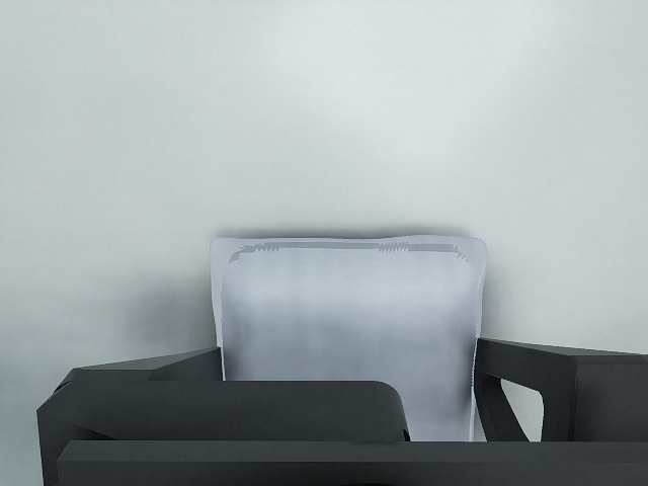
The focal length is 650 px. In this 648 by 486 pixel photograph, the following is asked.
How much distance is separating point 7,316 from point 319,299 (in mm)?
115

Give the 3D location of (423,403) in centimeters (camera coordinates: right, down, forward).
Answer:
(3.0, 4.8, 19.5)

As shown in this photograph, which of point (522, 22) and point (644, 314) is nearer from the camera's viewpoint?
point (522, 22)

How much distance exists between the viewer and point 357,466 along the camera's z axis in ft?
0.34

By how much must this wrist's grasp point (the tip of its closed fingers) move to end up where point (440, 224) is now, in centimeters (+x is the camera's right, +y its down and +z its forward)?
(3.1, -4.5, 0.3)

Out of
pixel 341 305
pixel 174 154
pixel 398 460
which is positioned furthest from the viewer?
pixel 174 154

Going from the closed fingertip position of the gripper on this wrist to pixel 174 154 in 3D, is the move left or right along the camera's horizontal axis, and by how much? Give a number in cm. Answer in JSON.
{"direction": "left", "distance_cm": 5.6}

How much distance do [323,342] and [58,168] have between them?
0.339 feet

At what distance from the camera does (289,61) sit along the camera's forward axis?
200mm

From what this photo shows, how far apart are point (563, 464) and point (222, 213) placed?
13.9cm

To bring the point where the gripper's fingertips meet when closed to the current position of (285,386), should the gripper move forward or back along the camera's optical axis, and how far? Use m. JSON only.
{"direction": "back", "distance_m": 0.082}

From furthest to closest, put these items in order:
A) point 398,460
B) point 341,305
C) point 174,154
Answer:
point 174,154, point 341,305, point 398,460

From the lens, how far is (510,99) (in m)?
0.20

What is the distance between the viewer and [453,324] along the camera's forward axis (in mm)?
190

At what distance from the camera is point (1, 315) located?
22.4cm

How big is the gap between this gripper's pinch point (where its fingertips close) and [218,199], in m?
0.07

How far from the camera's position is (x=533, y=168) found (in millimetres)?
209

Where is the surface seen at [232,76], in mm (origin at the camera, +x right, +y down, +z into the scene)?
(-29, -52, 202)

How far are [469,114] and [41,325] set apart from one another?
0.16 meters

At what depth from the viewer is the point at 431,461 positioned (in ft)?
0.34

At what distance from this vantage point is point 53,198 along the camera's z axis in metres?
0.21

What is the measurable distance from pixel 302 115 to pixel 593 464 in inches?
5.34

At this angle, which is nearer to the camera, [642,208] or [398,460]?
[398,460]

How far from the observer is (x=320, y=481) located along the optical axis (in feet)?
0.35

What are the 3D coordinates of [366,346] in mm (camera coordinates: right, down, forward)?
(12, 30, 190)

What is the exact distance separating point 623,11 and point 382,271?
0.11 meters
